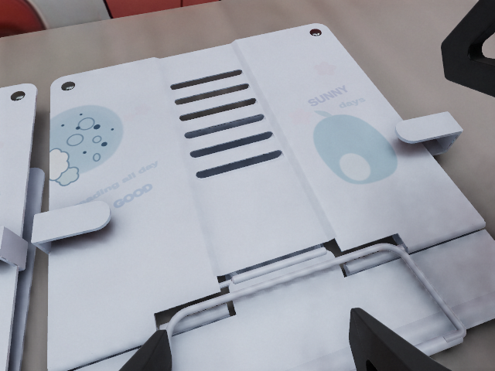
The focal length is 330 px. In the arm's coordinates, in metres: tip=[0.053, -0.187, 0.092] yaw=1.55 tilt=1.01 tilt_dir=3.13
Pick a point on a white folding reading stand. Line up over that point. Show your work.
White folding reading stand: at (350, 186)
Where the gripper would land: (260, 353)
Error right in the image ~ 0.054 m
Error up in the image ~ 0.076 m
Image right, in the arm's axes = (cos(yaw), sin(yaw)) = (cos(1.55), sin(1.55)) = (0.021, 1.000)
Image up, in the arm's axes = (-sin(yaw), cos(yaw)) = (-1.000, 0.021)
Move = error right * image right + error up * image up = 0.054 * (0.021, 1.000) + 0.076 * (-1.000, 0.021) = (-0.075, 0.056) m
Target = tip + move = (0.053, -0.187) + (-0.075, 0.056) = (-0.022, -0.131) m
Length of the move = sqrt((-0.075)**2 + 0.056**2) = 0.094 m
Lined up to begin with (within 0.02 m)? 0.094 >= 0.02, so no
